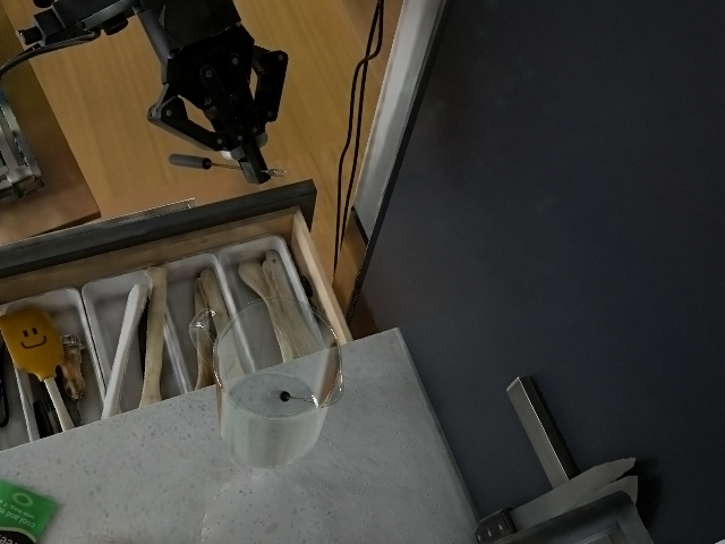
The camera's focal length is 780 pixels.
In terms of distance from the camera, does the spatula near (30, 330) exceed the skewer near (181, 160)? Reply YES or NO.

YES.

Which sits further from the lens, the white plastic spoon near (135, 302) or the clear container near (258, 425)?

white plastic spoon

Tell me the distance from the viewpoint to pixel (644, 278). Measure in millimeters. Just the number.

480

